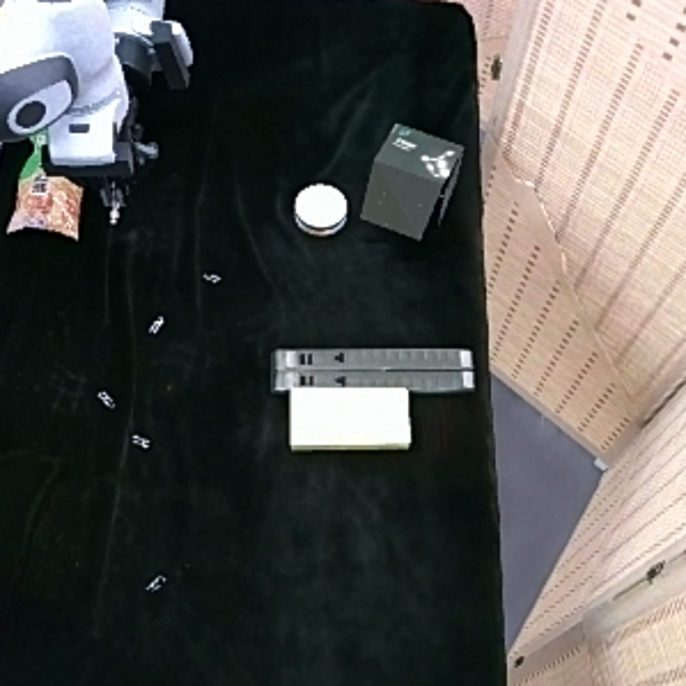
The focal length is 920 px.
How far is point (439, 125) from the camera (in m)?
1.465
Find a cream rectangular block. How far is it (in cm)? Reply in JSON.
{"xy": [347, 423], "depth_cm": 118.5}
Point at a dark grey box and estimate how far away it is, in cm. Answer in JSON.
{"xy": [391, 196], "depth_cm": 128.7}
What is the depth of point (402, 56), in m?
1.528
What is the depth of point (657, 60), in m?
1.200
